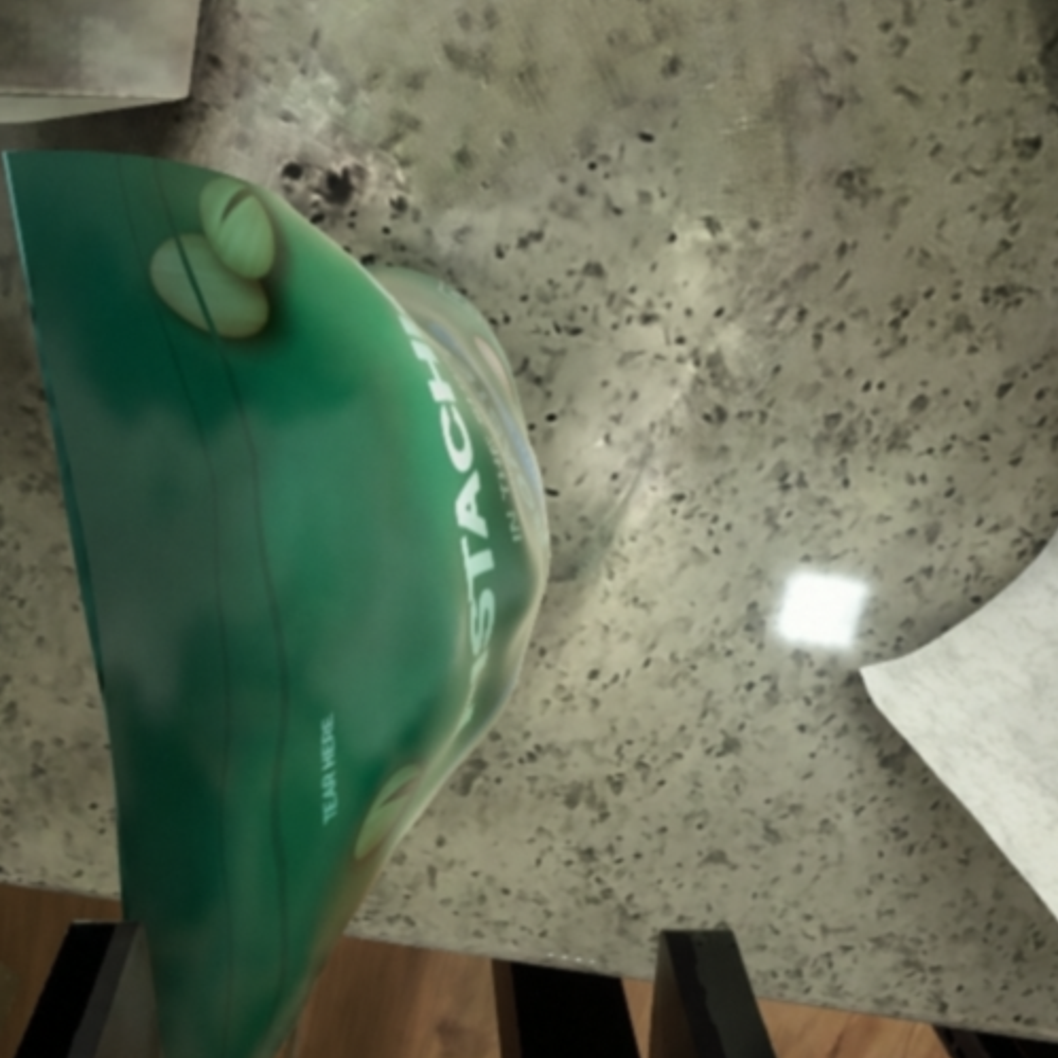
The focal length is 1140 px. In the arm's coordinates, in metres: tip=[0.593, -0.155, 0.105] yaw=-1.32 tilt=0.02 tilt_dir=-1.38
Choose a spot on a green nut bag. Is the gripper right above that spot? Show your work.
Green nut bag: pixel (314, 603)
Where the gripper would land: (404, 763)
Error right in the image ≈ -0.011 m
Error up in the image ≈ 0.033 m
Image right, in the arm's axes = (cos(yaw), sin(yaw)) = (cos(-1.32), sin(-1.32)) = (0.248, -0.969)
Image up, in the arm's axes = (-sin(yaw), cos(yaw)) = (0.969, 0.248)
Move = error right · image right + error up · image up = -0.011 · (0.248, -0.969) + 0.033 · (0.969, 0.248) = (0.029, 0.019) m
New position = tip + move = (0.593, -0.155) + (0.029, 0.019) = (0.622, -0.136) m
Distance to move = √(0.029² + 0.019²) = 0.035 m
Lined up (within 0.02 m)? 0.035 ≥ 0.02, so no
